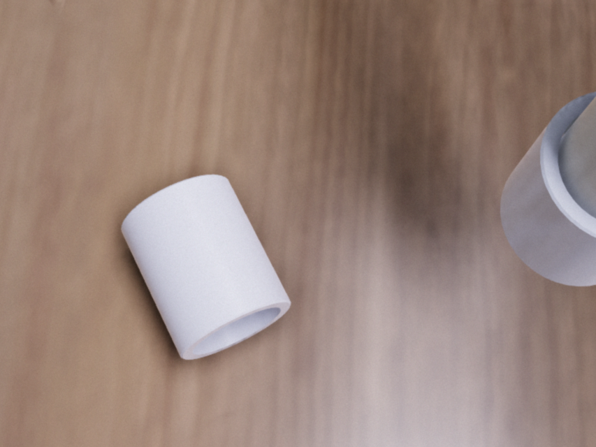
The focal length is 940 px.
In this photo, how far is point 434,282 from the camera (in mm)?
286

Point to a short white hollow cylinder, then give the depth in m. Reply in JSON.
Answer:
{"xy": [201, 222], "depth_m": 0.251}

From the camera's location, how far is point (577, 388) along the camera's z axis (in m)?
0.278

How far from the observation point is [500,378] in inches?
10.93

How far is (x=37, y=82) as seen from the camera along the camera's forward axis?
0.979 feet

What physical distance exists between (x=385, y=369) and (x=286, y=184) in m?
0.064

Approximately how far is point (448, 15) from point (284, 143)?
74mm

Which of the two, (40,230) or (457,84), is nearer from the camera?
(40,230)

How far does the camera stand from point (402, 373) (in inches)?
10.86

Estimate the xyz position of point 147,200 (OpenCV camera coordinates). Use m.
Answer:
(-0.041, -0.006, 0.254)

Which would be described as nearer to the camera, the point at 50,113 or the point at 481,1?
the point at 50,113

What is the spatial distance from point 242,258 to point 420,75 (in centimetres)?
9.9

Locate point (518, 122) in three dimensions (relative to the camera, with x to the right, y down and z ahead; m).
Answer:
(0.071, -0.033, 0.306)

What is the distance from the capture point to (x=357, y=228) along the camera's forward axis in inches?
11.41

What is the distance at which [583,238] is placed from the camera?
0.186 metres

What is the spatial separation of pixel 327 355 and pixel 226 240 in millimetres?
51

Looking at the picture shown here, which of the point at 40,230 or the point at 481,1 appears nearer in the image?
the point at 40,230

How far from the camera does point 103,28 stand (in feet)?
1.005
